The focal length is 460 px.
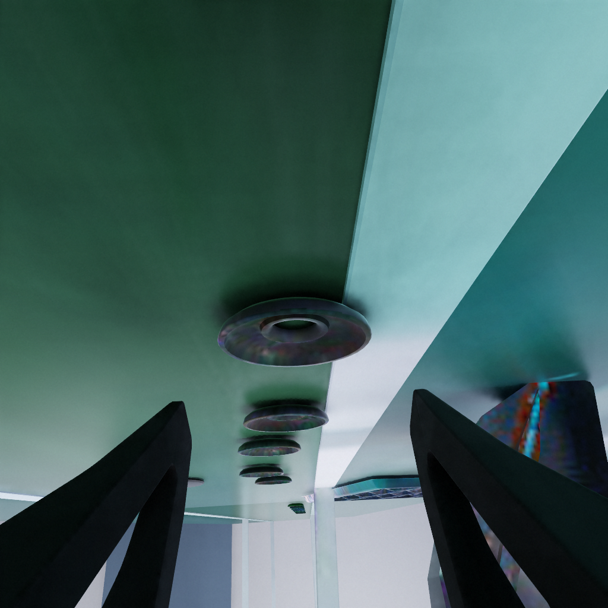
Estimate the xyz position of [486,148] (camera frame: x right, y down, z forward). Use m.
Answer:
(0.027, -0.023, 0.069)

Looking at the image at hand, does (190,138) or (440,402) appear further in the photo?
(440,402)

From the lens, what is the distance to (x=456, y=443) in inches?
3.25

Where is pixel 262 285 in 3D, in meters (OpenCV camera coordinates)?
(-0.010, -0.004, 0.109)

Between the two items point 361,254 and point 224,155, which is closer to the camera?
point 224,155

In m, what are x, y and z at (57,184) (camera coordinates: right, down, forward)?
(-0.040, -0.019, 0.074)

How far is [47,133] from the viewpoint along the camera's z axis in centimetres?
6.5

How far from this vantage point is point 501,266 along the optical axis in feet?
0.34

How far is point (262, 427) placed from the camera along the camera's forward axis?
231mm

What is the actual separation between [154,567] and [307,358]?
0.07 meters

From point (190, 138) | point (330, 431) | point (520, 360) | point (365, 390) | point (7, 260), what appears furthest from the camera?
point (330, 431)

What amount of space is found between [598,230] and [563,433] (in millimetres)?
129

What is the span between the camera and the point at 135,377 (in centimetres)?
16.6

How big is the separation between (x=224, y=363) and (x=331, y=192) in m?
0.09

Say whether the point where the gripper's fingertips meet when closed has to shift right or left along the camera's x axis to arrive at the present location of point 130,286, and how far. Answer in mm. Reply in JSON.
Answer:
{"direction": "left", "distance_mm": 39}

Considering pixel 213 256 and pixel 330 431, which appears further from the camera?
pixel 330 431

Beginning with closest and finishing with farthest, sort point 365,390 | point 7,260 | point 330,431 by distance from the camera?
point 7,260
point 365,390
point 330,431

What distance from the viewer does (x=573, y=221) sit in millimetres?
90

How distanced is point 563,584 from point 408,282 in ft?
0.21

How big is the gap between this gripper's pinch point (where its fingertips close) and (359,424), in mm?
154

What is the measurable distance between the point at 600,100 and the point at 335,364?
0.11 m

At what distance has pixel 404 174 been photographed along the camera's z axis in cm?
7.3

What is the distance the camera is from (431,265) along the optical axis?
0.10m

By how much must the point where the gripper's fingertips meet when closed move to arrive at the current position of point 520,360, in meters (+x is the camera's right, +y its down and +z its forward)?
(0.081, -0.006, 0.057)

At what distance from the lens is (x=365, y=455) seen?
38.7 cm

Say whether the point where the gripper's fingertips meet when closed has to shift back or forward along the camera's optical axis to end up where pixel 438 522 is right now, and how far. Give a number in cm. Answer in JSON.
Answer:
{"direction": "back", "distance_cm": 1.7}

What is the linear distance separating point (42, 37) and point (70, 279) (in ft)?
0.19
